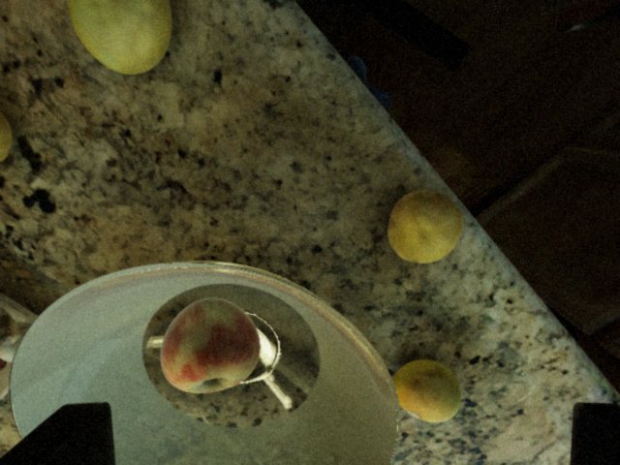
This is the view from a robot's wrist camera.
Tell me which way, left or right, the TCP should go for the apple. Left
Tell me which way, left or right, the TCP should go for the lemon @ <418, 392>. Right
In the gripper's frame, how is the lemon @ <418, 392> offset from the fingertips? Right: 9.7 cm, down: 13.1 cm, forward: 21.8 cm
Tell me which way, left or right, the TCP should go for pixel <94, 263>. Left
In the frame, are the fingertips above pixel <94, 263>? No
